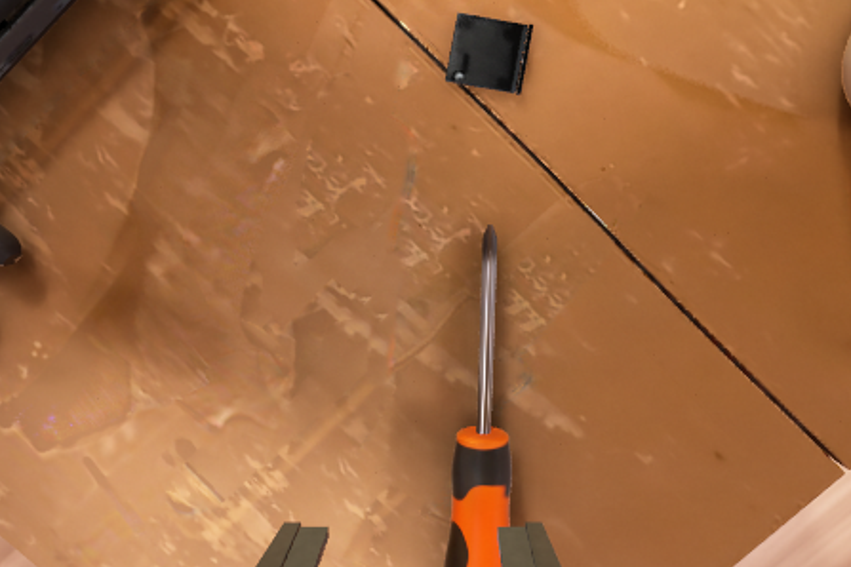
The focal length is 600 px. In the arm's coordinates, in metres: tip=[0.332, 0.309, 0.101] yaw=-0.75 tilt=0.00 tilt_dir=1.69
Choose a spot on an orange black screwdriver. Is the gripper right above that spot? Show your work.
Orange black screwdriver: pixel (476, 446)
Where the gripper would land: (424, 448)
Gap right in the picture ~ 0.019 m
Gap up in the picture ~ 0.010 m
Picture right, in the arm's axes = (cos(yaw), sin(yaw)) = (cos(-0.75), sin(-0.75)) = (0.732, -0.682)
Picture up, in the arm's axes = (-sin(yaw), cos(yaw)) = (0.682, 0.732)
Move = gap right * picture right + gap up * picture up = 0.019 * (0.732, -0.682) + 0.010 * (0.682, 0.732) = (0.021, -0.006) m
Target = tip + move = (0.332, 0.309) + (0.021, -0.006) = (0.353, 0.303) m
Distance to move = sqrt(0.021**2 + (-0.006)**2) = 0.022 m
Lined up (within 0.02 m)? 0.022 >= 0.02, so no
